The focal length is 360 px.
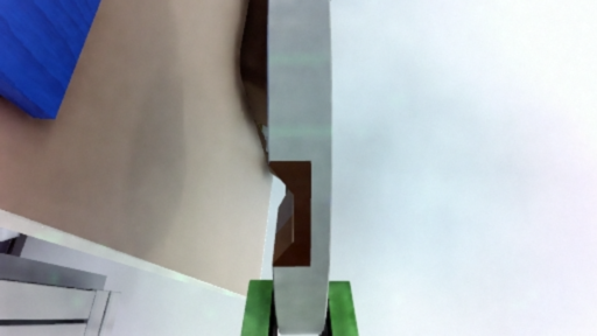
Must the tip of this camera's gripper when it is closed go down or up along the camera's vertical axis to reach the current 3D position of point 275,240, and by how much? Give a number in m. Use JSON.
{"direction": "up", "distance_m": 0.026}

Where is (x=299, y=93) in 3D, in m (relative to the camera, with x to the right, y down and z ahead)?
(0.000, -0.014, 0.067)

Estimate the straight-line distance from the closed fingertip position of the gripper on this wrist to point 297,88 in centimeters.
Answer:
7.4

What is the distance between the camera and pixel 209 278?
257mm

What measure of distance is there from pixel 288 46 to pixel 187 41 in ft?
0.46

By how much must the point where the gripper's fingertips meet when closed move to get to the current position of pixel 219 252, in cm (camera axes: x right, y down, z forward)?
(-6.1, 2.2, 16.7)

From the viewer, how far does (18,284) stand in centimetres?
27.0

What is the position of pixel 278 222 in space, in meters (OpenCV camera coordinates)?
(-0.005, 0.014, 0.091)

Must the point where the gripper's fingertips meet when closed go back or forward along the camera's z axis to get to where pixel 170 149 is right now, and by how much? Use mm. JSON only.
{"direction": "forward", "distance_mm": 65}

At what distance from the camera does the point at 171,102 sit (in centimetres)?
17.6

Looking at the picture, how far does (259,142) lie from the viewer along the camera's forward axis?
1.378 feet

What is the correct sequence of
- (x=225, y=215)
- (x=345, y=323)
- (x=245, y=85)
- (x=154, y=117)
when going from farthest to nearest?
(x=245, y=85) → (x=225, y=215) → (x=154, y=117) → (x=345, y=323)

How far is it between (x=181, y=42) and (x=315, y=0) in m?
0.13

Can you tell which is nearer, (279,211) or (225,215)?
(279,211)

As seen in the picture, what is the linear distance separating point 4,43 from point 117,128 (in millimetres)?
56

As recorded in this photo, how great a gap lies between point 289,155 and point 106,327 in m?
0.42

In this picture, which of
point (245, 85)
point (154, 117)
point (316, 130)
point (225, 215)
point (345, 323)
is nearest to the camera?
point (316, 130)

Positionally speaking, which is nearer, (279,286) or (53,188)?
(279,286)

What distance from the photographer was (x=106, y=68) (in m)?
0.12

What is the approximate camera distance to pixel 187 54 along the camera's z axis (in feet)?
0.63

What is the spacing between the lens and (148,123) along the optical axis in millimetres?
155

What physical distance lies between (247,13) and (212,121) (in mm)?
122

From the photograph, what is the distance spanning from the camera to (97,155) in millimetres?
121

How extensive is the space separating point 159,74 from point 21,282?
8.81 inches

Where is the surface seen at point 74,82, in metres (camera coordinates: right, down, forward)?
(-0.066, -0.025, 0.108)

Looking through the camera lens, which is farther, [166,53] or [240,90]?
[240,90]

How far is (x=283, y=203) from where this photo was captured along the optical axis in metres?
0.10
